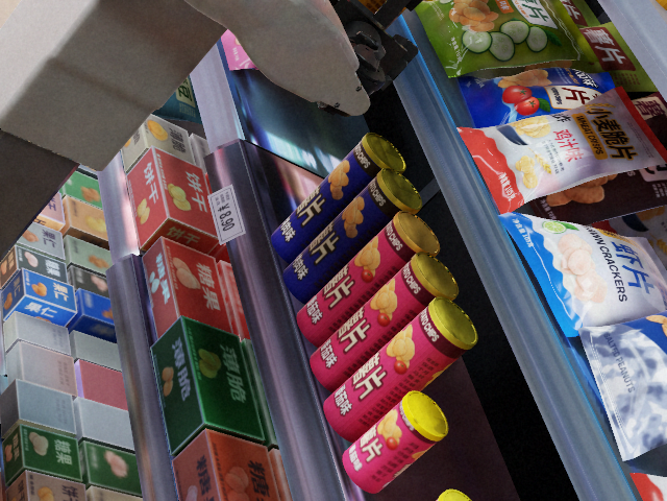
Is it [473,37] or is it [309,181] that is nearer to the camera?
[473,37]

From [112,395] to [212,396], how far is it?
527 mm

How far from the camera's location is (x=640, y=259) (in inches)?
54.32

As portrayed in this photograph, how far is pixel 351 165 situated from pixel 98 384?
0.801 metres

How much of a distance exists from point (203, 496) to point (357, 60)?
0.656 meters

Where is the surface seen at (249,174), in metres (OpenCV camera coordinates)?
(-0.124, -0.112, 1.825)

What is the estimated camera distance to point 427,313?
4.771ft

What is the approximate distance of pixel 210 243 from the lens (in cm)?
205.4

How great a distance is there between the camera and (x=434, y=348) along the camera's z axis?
1.446 meters

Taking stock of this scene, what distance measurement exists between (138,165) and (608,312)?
105.2 cm

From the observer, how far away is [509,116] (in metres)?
1.541

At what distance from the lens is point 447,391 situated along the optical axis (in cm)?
178.8

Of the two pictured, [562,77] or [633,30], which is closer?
[633,30]

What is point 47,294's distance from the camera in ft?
7.344

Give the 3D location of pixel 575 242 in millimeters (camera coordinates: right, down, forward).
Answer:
(267, -9, 1356)

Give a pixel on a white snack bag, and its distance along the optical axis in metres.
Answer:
(510, 163), 1.433 metres

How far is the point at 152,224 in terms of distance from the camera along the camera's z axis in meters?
2.018

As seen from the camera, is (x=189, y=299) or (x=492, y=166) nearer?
(x=492, y=166)
